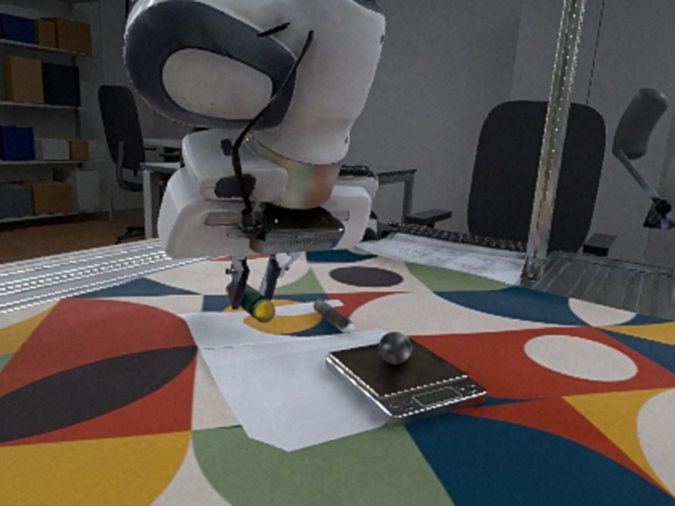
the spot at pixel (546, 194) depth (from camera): 886 millimeters
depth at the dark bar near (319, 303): 662 millimeters
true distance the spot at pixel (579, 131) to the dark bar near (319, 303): 1513 millimeters
